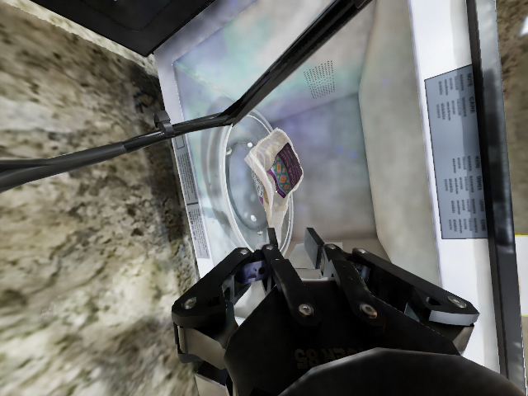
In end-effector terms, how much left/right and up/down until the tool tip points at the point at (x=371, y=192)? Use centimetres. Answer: Roughly 21.8 centimetres to the right and 0.4 centimetres up.
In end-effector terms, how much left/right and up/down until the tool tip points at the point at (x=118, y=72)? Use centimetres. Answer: Roughly 18.5 centimetres to the left and 17.0 centimetres up.
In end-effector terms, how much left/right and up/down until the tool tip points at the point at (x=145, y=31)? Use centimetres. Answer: Roughly 13.4 centimetres to the left and 19.1 centimetres up.
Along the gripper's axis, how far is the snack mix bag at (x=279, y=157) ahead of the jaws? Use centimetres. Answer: 13.2 centimetres from the fingertips.
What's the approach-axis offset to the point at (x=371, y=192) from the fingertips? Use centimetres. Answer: Estimated 19.9 centimetres.
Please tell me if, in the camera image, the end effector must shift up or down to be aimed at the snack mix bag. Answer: Up.
